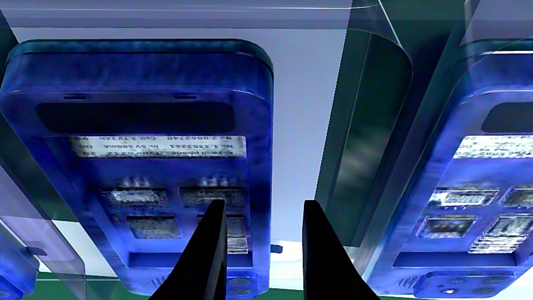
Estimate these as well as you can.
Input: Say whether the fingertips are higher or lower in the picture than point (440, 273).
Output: Higher.
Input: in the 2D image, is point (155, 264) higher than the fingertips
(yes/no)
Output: No.
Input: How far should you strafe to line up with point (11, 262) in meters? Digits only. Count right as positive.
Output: -0.088
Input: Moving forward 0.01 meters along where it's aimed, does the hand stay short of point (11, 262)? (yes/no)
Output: Yes.
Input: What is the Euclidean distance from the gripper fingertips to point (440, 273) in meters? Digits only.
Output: 0.080
